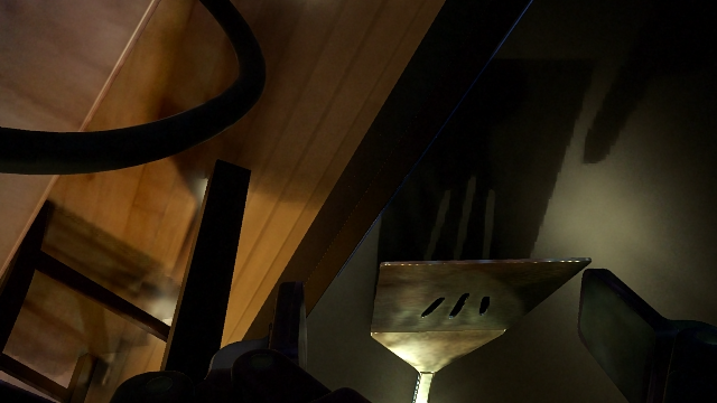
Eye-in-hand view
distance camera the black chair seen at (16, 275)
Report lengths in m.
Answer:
1.074
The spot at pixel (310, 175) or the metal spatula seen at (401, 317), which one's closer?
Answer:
metal spatula seen at (401, 317)
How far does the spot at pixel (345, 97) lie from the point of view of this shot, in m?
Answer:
1.047
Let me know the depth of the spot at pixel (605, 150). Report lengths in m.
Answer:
0.176
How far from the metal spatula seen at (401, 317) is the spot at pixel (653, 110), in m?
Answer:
0.103
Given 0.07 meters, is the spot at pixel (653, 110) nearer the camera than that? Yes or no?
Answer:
no
